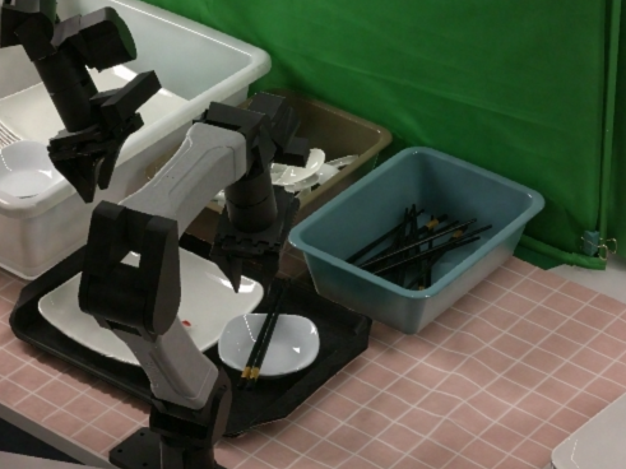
Operator: What's the camera's distance to the point at <330, 286>? Measure in feet.
Robot: 9.2 ft
Operator: Depth comparison between the point at <273, 159> and the point at <365, 145>: which is farther?
Robot: the point at <365, 145>
Operator: What's the depth to the black chopstick at <262, 333>? Measure in feet.
Robot: 8.9 ft
